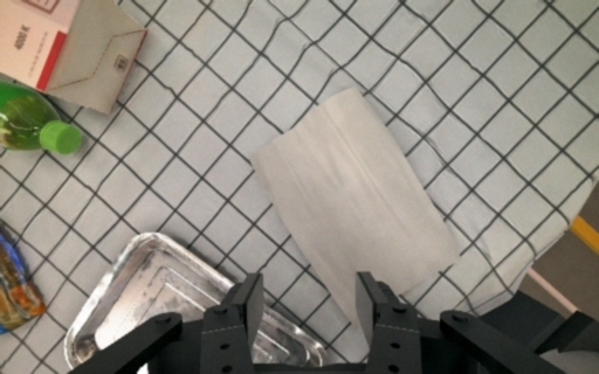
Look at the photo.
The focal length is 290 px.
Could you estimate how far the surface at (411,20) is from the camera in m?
0.300m
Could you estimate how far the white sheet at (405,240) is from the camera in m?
0.311m
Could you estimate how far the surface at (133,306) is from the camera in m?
0.326m
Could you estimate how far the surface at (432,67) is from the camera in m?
0.301m
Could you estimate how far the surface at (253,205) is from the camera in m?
0.316m
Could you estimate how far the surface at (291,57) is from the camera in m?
0.306m
